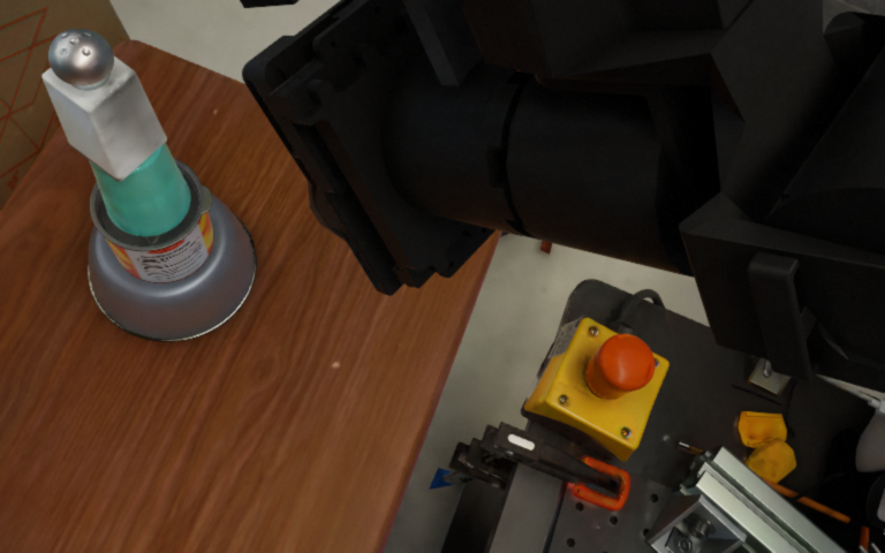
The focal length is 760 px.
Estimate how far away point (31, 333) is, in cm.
52.4
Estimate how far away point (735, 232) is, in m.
0.147
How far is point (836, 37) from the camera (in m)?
0.178
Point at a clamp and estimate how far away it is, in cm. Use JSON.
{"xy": [610, 485], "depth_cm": 53.1}
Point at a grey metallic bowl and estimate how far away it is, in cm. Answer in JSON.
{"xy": [198, 302], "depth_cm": 51.2}
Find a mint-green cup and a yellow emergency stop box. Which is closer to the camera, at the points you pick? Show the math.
Mint-green cup: pixel (144, 194), depth ≈ 41.2 cm
Yellow emergency stop box: pixel (585, 386), depth ≈ 52.3 cm
Compare the depths: 41.2 < 52.3
Answer: mint-green cup
